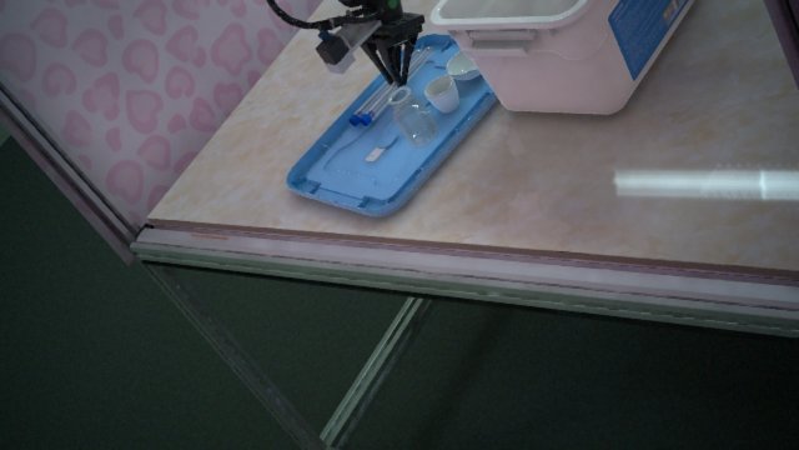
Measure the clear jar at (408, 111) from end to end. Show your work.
Physical span ≈ 8.6 cm
Edge pixels: (395, 90), (430, 144)
Span in the image = √((430 − 395)² + (144 − 90)²) = 64 px
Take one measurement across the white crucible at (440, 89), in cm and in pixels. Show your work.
Physical span ≈ 5.2 cm
Edge pixels: (432, 80), (457, 106)
Span in the image = √((457 − 432)² + (106 − 80)²) = 36 px
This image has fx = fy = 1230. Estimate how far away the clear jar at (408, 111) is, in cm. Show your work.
Depth = focal length × physical span / span in the image = 1230 × 8.6 / 64 = 165.3 cm
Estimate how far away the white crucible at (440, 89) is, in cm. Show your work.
Depth = focal length × physical span / span in the image = 1230 × 5.2 / 36 = 177.7 cm
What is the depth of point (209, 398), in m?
2.80
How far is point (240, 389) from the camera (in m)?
2.77
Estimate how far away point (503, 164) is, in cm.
155.3
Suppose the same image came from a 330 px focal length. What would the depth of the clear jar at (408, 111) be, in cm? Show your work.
Depth = focal length × physical span / span in the image = 330 × 8.6 / 64 = 44.3 cm
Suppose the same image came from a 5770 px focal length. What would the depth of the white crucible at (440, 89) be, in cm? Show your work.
Depth = focal length × physical span / span in the image = 5770 × 5.2 / 36 = 833.4 cm
